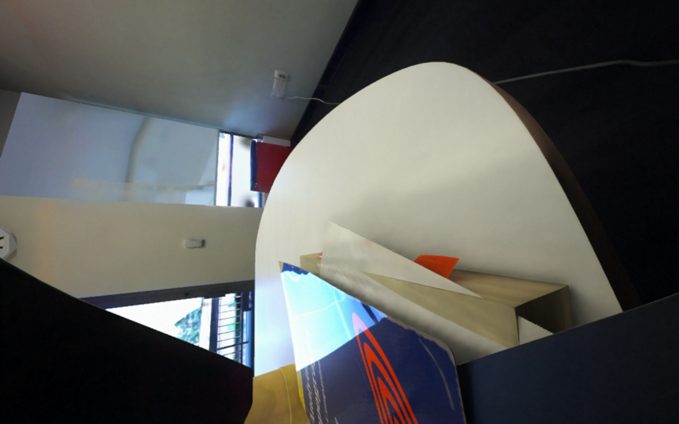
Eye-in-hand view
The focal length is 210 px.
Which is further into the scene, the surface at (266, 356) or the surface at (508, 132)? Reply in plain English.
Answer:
The more distant is the surface at (266, 356).
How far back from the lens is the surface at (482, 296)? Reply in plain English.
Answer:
Somewhere near 8.3 cm.
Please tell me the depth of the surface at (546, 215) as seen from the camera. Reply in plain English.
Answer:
Somewhere near 9.8 cm.
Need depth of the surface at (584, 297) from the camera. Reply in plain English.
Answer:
About 8.7 cm from the camera.
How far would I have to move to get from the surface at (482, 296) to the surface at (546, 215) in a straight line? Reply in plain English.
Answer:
About 5.3 cm.
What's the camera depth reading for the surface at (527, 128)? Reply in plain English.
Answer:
About 10.6 cm.
